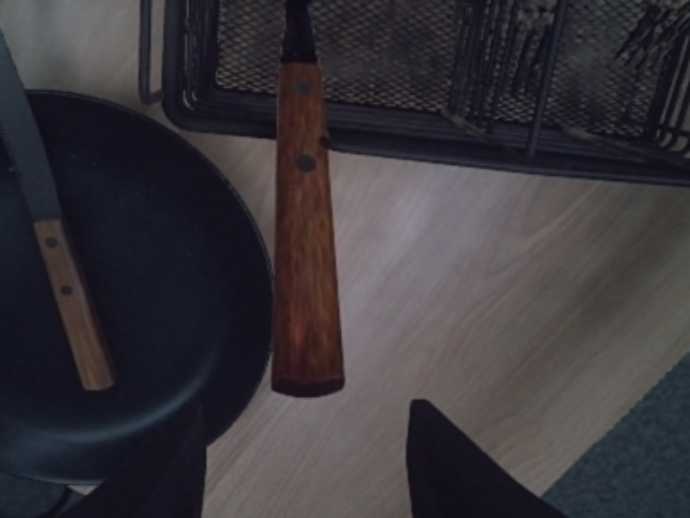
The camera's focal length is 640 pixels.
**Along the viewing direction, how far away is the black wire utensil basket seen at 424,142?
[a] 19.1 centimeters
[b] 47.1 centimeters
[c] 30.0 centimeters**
[a] 19.1 centimeters

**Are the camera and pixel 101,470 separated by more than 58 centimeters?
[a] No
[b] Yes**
[a] No

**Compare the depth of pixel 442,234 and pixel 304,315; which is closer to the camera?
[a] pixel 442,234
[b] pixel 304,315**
[b] pixel 304,315

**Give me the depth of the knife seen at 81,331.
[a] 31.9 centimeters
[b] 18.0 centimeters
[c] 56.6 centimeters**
[a] 31.9 centimeters

